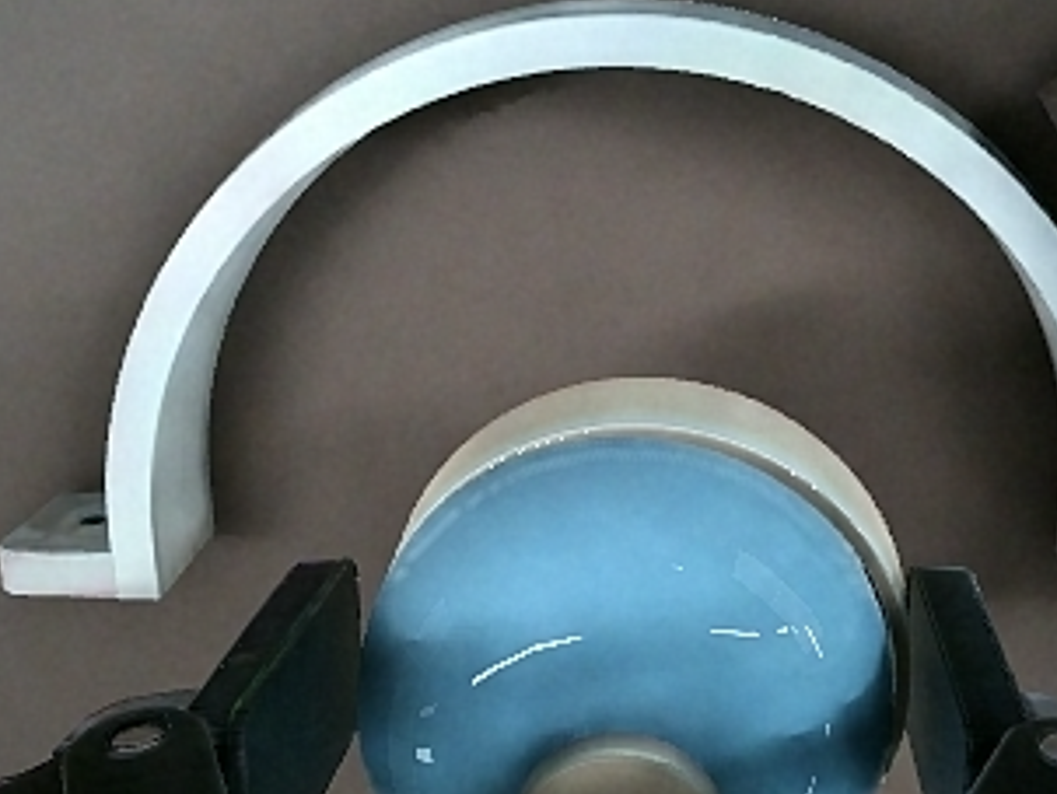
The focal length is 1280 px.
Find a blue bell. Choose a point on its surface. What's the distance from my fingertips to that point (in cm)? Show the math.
Where the fingertips would meet: at (647, 619), depth ≈ 16.3 cm
Blue bell: at (747, 687), depth ≈ 12.4 cm
Ahead = object depth - fingertip depth = 12.4 - 16.3 = -3.9 cm
Right of the fingertips ≈ 1.0 cm
Down from the fingertips ≈ -0.2 cm
Distance = √(ahead² + right² + down²) = √((-3.9)² + 1.0² + (-0.2)²) = 4.0 cm
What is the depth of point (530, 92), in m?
0.20
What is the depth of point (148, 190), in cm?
21.0
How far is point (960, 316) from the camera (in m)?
0.21
